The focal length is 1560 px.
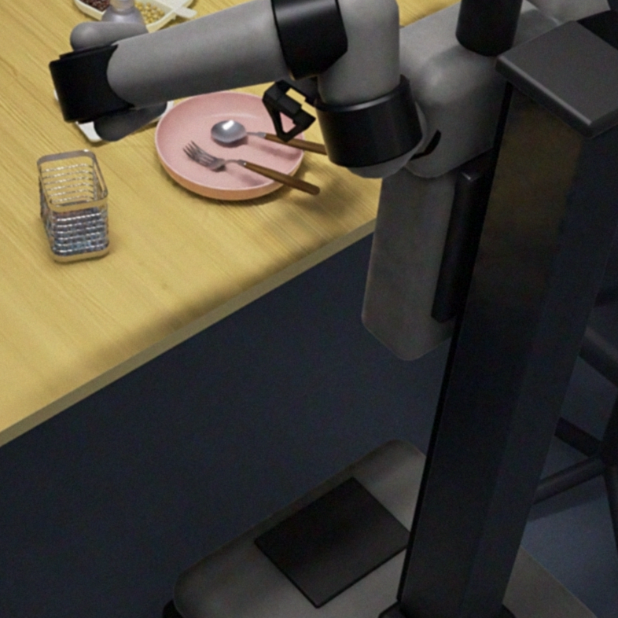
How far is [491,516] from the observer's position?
1.892m

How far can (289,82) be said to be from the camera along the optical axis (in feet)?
6.077

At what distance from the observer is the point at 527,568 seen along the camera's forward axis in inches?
91.82

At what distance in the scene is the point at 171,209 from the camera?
202.8 cm

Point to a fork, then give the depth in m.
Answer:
(266, 172), 2.032 m

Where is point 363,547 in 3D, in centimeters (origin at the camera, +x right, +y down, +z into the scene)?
(8.1, 35.6, 232.7)

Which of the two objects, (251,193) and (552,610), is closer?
(251,193)

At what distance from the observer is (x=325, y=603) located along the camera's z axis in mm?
2259

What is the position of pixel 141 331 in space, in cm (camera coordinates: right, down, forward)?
(-20.0, 2.7, 187.9)

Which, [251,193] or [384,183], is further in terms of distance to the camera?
[251,193]

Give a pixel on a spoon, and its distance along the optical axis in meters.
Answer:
(237, 130), 2.132 meters

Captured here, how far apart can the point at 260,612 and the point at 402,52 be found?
991 millimetres

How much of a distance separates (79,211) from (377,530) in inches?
27.51

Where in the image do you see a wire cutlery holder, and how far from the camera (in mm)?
(50, 226), 1913 mm

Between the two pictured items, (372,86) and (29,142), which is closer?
(372,86)

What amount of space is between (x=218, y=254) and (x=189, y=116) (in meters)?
0.258

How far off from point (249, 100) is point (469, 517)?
65.7cm

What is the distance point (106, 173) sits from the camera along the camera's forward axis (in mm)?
2066

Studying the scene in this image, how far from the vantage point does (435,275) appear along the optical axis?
1.712 meters

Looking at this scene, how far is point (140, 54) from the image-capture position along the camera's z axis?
1495 millimetres
